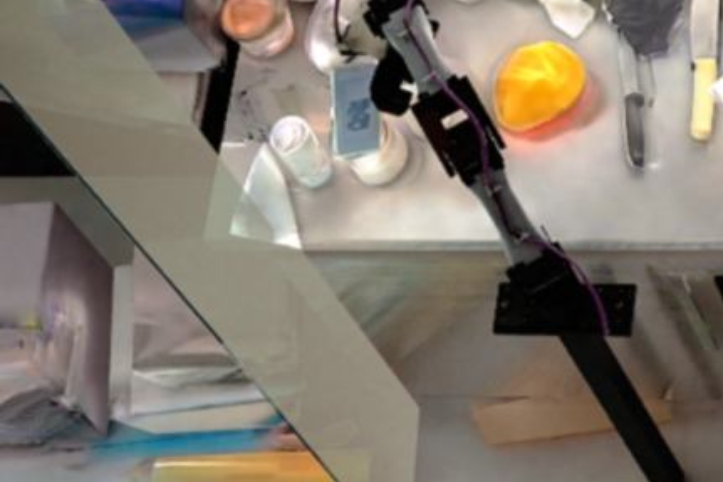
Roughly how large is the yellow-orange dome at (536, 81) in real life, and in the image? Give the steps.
True span ≈ 14.6 cm
Endpoints: (495, 102), (580, 60)
Span in the image = √((580 - 495)² + (102 - 60)²) = 95 px
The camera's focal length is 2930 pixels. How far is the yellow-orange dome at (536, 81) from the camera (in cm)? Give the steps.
Depth = focal length · true span / span in the image = 2930 · 14.6 / 95 = 450.3 cm
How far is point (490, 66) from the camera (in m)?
4.579
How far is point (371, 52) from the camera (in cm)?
433.5
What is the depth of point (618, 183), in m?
4.412
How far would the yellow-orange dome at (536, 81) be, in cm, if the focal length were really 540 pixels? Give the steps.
Depth = focal length · true span / span in the image = 540 · 14.6 / 95 = 83.0 cm
